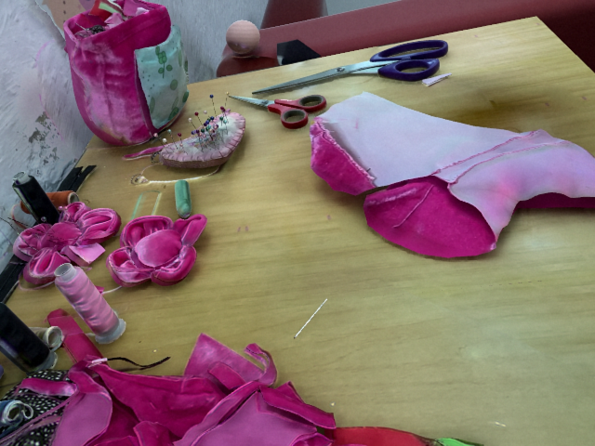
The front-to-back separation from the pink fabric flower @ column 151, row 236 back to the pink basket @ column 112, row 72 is 93 millimetres.
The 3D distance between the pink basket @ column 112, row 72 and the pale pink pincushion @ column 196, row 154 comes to 118 millimetres.
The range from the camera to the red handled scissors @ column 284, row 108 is 533 millimetres.
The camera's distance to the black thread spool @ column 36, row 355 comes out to 330 millimetres.
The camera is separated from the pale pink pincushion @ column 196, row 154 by 484 millimetres.
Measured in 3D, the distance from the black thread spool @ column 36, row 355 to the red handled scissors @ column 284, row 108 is 335 millimetres.
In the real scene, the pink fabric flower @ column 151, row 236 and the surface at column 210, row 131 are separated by 121 millimetres, point to point.
